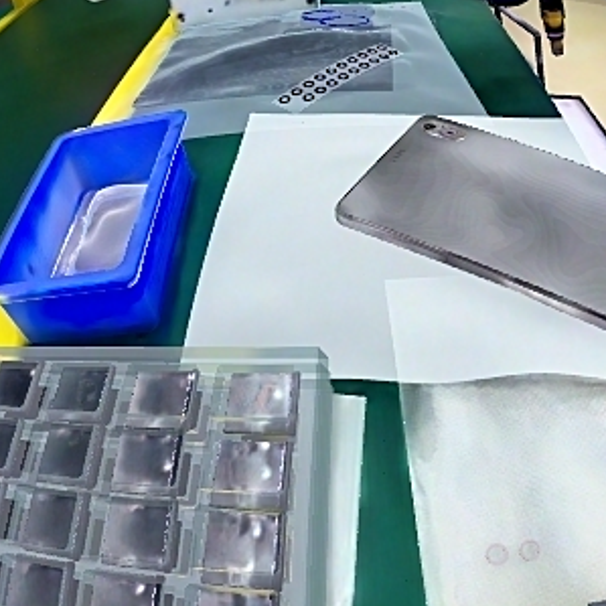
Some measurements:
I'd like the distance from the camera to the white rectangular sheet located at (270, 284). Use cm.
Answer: 27.5 centimetres.
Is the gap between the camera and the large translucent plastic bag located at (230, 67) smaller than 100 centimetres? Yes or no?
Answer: Yes.
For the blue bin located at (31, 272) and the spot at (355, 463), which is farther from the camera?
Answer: The blue bin located at (31, 272).
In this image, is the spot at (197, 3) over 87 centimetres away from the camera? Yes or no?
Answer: No.
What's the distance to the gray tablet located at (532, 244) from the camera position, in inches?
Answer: 10.3 inches.
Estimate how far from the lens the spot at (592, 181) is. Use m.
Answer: 0.294 metres.
